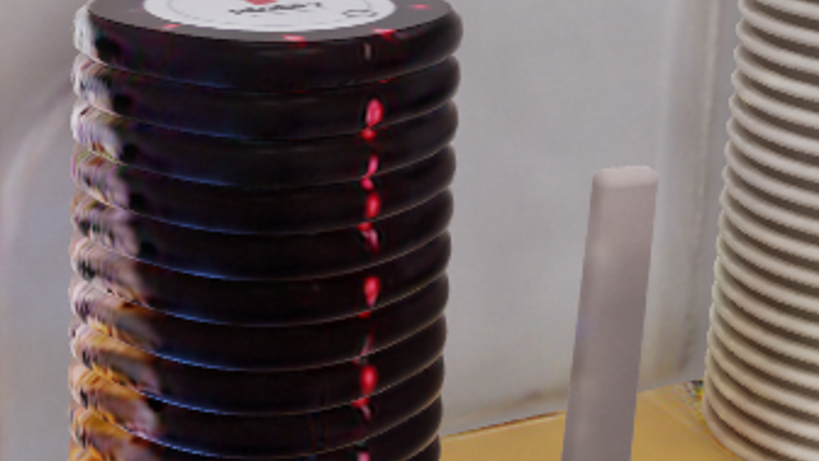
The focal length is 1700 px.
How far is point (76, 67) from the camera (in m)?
0.477
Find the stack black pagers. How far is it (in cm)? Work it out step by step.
Pixel: (335, 47)
Opposite edges: (73, 32), (463, 32)
Size in the image = 463 - 73 = 390 px
True size ~ 10.7 cm
Depth = focal length * true size / size in the image = 1700 * 10.7 / 390 = 46.6 cm
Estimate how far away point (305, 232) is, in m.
0.452
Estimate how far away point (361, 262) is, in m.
0.459
